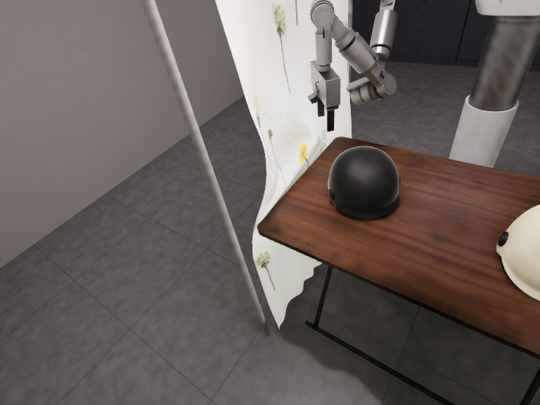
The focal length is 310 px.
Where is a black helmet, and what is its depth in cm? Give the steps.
Position in the image: (364, 168)
Edge pixels: (327, 182), (400, 182)
Apparent size = 400 - 327 = 73 px
True size: about 22.1 cm
Distance from the camera = focal length * true size / apparent size = 310 * 22.1 / 73 = 93.8 cm
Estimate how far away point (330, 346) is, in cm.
142.2
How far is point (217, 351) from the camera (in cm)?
148.8
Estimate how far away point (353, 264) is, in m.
0.858
